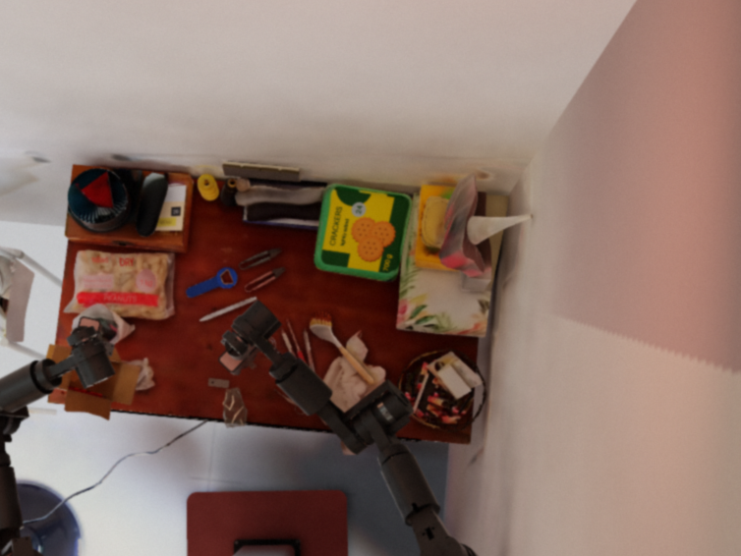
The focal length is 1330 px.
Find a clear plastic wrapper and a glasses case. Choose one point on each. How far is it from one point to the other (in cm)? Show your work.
Clear plastic wrapper: at (239, 415), depth ≈ 302.0 cm
Glasses case: at (146, 226), depth ≈ 297.4 cm
Difference in the image plane ≈ 47.5 cm
Depth difference = 302.0 - 297.4 = 4.6 cm
Total distance = √(difference in the image plane² + depth difference²) = √(47.5² + 4.6²) = 47.7 cm
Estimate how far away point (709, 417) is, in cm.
125.0
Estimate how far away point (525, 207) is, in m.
2.705
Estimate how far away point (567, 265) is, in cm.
212.5
